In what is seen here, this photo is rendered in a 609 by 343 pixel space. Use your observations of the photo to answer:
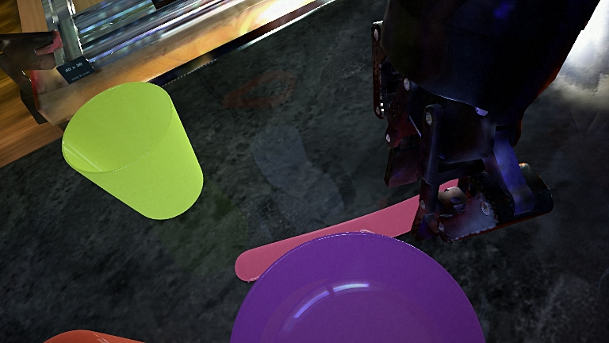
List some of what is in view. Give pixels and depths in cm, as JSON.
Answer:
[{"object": "green cup", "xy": [128, 122], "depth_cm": 33.9}]

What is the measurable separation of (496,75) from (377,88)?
0.12 meters

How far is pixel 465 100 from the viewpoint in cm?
17.2

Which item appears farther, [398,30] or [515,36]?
[398,30]

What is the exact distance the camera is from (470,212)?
0.647 ft

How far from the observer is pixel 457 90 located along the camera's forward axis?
169mm

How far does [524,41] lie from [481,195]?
2.50 inches

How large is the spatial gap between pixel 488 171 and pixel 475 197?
1.3cm

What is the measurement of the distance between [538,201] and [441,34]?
7.9cm

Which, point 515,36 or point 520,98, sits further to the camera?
point 520,98

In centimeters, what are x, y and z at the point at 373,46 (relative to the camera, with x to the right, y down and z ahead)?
(4.0, -7.2, 26.2)

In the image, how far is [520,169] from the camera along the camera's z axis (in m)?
0.19

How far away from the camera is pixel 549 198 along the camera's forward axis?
0.599 feet

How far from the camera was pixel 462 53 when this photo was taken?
0.518 ft

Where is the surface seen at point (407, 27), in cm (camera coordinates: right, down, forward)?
(3.8, -5.3, 16.7)

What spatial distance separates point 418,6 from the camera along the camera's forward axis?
0.16 metres

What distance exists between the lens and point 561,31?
0.491 ft

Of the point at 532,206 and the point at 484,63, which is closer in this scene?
the point at 484,63
